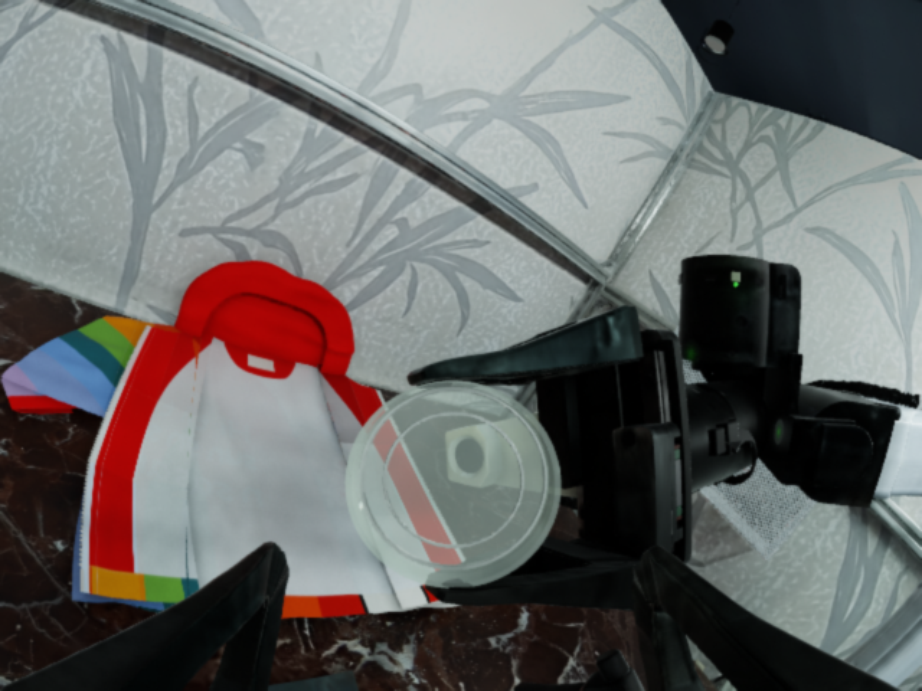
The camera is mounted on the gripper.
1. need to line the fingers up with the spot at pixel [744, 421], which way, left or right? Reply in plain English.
Confirmed: right.
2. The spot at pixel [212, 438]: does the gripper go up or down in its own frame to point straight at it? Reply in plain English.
For pointing at the spot at pixel [212, 438], the required vertical shift in the gripper frame is down.
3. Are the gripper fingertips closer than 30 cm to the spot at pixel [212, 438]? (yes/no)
No.
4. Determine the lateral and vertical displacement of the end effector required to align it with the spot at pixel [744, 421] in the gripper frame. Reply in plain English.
Aligning the claw with the spot at pixel [744, 421] in the end effector's frame takes 14.9 cm right and 1.3 cm down.
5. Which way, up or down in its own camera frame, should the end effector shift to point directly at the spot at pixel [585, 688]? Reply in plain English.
That's a move down.
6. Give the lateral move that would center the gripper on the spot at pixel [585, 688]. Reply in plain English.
Roughly 6.7 cm right for the spot at pixel [585, 688].
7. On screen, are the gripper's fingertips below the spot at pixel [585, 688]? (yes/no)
No.
